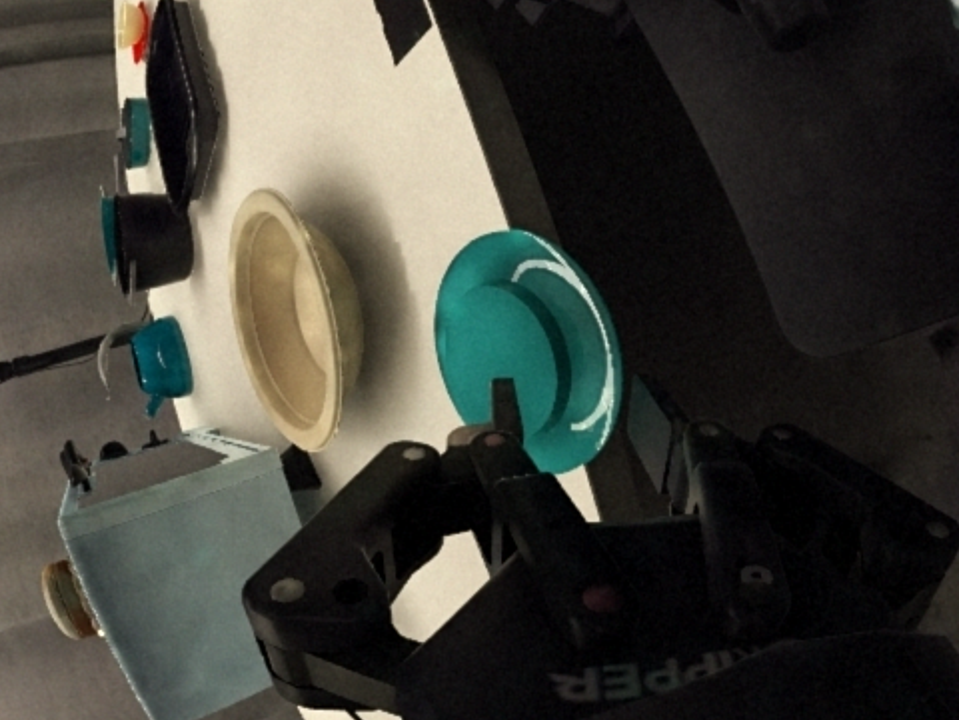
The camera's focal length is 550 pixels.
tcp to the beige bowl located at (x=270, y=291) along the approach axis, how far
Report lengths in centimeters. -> Approx. 20 cm.
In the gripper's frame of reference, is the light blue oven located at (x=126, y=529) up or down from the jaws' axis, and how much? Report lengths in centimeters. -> It's 15 cm down.
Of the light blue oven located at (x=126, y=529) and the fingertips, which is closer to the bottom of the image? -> The light blue oven located at (x=126, y=529) is closer to the bottom edge than the fingertips.
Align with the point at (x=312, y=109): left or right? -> Easy: left.
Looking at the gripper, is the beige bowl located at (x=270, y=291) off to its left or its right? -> The answer is left.
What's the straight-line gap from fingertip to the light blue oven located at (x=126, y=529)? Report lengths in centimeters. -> It measures 32 cm.
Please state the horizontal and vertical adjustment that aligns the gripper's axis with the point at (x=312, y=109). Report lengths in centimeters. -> You'd move 13 cm left and 11 cm up.
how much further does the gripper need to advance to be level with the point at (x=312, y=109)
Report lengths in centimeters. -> 17 cm from the fingertips.
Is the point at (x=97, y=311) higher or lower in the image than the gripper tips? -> The point at (x=97, y=311) is higher in the image.
